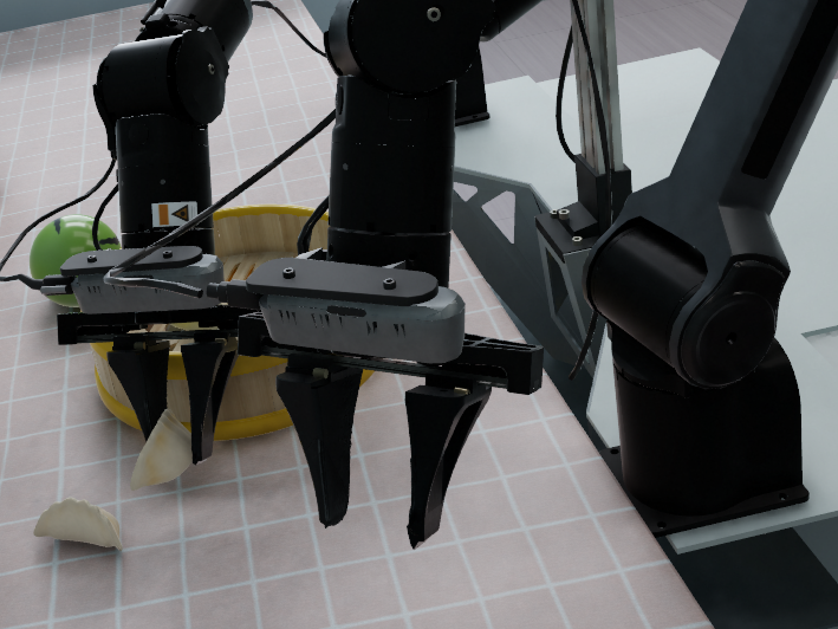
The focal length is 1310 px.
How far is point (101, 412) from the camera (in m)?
0.922
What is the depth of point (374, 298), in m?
0.517
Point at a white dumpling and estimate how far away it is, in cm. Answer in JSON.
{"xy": [155, 462], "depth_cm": 76.9}
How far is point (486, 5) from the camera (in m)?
0.576
